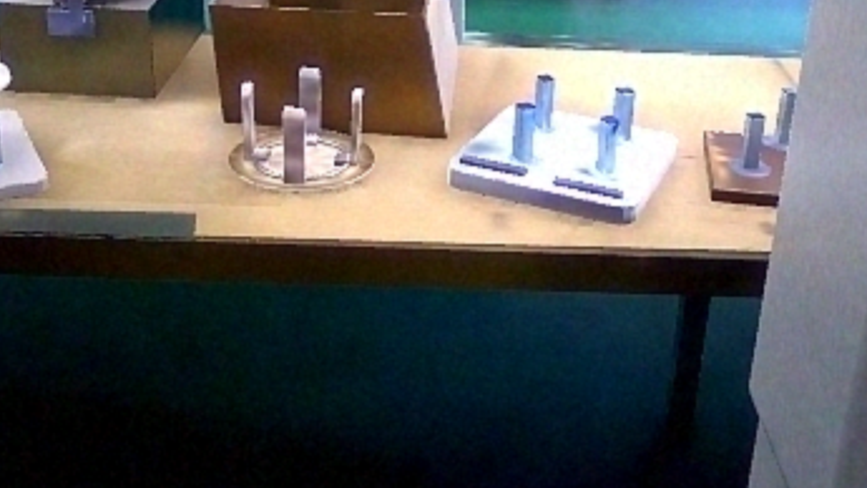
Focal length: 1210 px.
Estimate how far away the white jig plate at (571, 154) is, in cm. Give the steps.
Real size ≈ 14.8 cm
Edges: (487, 125), (667, 166)
Size in pixels = √((667 - 487)² + (166 - 125)²) = 185 px
Depth = focal length · real size / size in pixels = 1210 · 14.8 / 185 = 96.8 cm
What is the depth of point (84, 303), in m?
2.137
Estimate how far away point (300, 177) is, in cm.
87.3
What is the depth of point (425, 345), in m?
2.081
